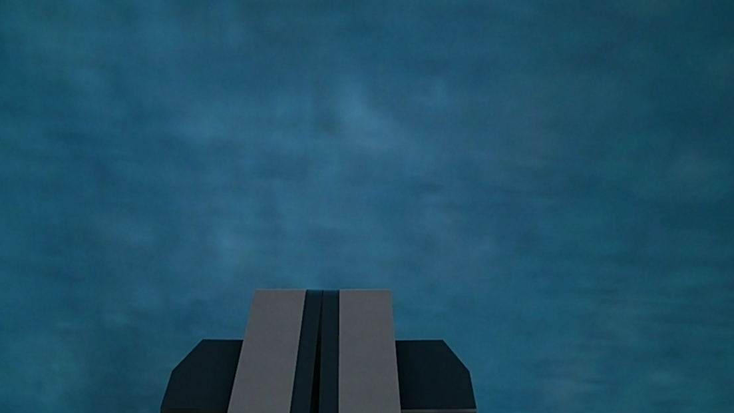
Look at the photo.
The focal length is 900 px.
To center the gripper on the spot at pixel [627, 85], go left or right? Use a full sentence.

The lateral correction needed for the spot at pixel [627, 85] is to the right.

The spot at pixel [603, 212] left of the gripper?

no

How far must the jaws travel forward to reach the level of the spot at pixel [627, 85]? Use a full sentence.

Measured along the approach axis, the fingertips are short of the spot at pixel [627, 85] by 0.063 metres.

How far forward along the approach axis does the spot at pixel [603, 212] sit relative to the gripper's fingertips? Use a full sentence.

Looking down the gripper's axis, the fingertips are behind the spot at pixel [603, 212] by 0.067 metres.

